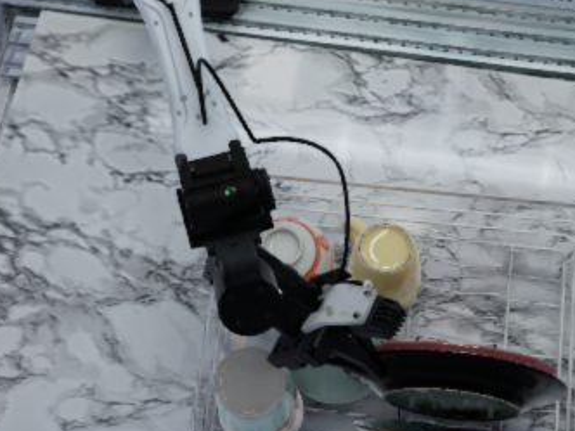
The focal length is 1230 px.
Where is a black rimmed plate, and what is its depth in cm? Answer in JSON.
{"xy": [452, 393], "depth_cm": 120.2}
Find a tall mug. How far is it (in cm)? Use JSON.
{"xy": [271, 411], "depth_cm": 122.4}
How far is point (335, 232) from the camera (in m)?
1.434
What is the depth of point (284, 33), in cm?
157.3
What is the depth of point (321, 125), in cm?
151.6
